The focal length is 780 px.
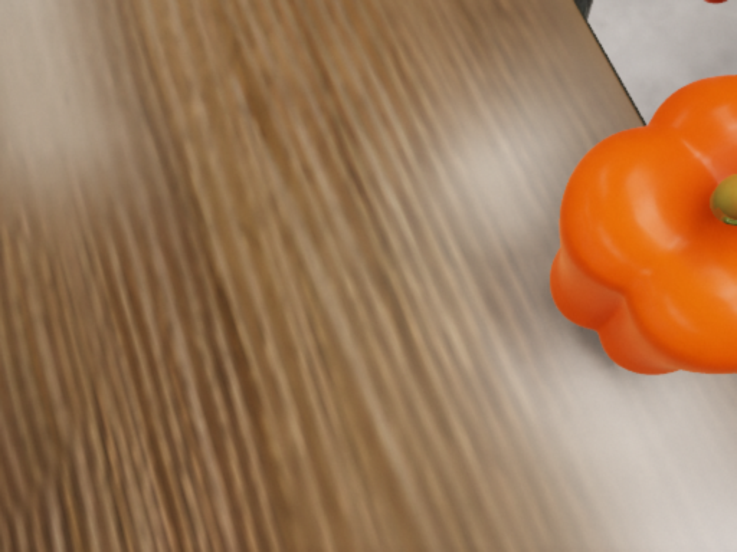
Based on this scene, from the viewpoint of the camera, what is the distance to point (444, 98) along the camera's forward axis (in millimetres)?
194

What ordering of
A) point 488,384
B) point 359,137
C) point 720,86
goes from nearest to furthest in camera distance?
point 720,86 → point 488,384 → point 359,137

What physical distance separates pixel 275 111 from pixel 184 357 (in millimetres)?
66

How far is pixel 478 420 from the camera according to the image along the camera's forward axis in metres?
0.169

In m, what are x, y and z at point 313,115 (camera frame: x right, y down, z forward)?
(-0.014, -0.040, 0.196)

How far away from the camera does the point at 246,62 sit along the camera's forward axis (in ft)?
0.667

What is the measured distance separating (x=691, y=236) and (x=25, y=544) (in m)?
0.151

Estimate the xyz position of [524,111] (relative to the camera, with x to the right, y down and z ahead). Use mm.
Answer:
(38, -40, 190)

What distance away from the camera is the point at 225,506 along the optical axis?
170 millimetres

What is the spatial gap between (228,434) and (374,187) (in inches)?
2.65

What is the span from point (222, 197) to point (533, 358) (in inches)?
3.31

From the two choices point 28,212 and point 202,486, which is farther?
point 28,212

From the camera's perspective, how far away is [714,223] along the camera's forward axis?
122mm

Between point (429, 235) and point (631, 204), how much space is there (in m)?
0.066

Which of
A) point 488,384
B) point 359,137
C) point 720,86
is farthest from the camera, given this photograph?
point 359,137

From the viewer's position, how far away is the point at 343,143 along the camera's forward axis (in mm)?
193

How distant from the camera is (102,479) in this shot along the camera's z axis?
17.4 cm

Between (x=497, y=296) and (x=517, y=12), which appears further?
(x=517, y=12)

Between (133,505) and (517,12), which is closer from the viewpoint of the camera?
(133,505)

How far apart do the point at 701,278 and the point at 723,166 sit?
2.0cm

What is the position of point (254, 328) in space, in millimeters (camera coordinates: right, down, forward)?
(-27, 12, 181)

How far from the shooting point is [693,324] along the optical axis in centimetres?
11.7

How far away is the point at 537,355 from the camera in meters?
0.172
